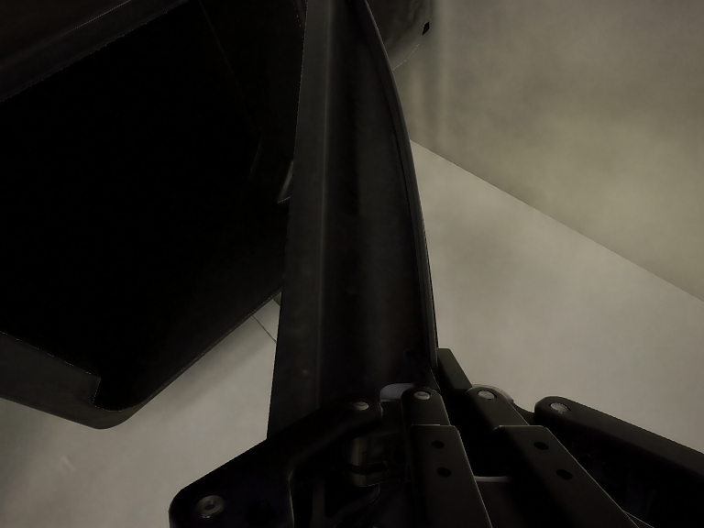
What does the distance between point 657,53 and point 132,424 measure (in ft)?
3.29

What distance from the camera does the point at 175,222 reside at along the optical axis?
826 millimetres

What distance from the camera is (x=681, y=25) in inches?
20.20

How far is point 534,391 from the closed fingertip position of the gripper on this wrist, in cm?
60.8

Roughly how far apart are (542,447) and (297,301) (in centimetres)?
9.2

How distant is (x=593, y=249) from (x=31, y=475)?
1.11m

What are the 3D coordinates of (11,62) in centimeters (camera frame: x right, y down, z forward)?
(-26.5, -15.7, 31.9)

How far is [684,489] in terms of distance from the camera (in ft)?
0.29

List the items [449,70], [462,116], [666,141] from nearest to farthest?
[666,141] < [449,70] < [462,116]

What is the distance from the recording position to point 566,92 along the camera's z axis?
26.79 inches

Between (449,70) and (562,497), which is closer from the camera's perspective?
(562,497)

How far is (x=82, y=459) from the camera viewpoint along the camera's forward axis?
70.9cm

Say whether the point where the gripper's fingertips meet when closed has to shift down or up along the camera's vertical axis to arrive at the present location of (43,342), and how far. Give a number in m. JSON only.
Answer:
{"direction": "down", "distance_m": 0.049}

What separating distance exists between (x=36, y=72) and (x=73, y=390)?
0.40m

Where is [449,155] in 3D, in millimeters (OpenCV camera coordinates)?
(240, -267, 1009)

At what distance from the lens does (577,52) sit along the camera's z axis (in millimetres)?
629

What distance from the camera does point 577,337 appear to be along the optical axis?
72.2 centimetres

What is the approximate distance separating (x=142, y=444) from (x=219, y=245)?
0.37 meters

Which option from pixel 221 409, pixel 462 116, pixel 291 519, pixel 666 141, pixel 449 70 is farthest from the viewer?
pixel 462 116

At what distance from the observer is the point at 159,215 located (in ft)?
2.77

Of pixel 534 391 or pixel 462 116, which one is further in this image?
pixel 462 116

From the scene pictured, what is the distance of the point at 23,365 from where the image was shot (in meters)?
0.47

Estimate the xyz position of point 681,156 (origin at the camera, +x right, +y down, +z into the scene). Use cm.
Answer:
(48.8, -16.0, 60.7)

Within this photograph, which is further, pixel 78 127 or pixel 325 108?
pixel 78 127

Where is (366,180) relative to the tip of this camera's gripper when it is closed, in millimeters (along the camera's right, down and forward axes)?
(-21, -93, 77)

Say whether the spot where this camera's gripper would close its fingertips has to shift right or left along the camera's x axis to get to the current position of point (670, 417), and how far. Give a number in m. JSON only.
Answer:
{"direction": "right", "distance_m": 0.461}

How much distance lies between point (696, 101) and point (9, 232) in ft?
3.19
